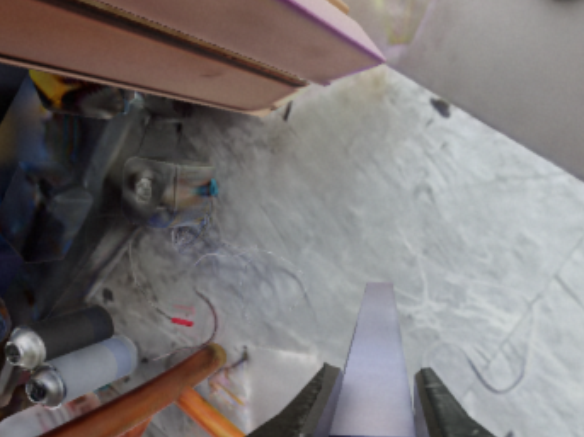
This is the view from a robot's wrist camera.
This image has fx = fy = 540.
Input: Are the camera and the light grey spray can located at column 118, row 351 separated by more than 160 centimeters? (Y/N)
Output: N
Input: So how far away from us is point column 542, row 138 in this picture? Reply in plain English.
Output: The distance from the camera to point column 542, row 138 comes out to 52.4 centimeters.
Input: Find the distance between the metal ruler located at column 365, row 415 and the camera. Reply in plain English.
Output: The metal ruler located at column 365, row 415 is at a depth of 12.3 centimeters.
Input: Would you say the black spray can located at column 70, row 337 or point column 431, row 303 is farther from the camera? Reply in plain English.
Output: Of the black spray can located at column 70, row 337 and point column 431, row 303, the one with the larger depth is the black spray can located at column 70, row 337.
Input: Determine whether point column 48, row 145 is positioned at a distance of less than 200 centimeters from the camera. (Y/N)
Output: Y
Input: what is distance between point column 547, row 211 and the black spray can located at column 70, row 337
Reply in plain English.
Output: From point column 547, row 211 to the black spray can located at column 70, row 337 it is 62.8 centimeters.
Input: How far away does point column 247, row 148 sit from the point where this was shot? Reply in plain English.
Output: The camera is separated from point column 247, row 148 by 68.9 centimeters.
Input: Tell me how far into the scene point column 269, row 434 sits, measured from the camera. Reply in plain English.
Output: The photo places point column 269, row 434 at a depth of 9.5 centimeters.
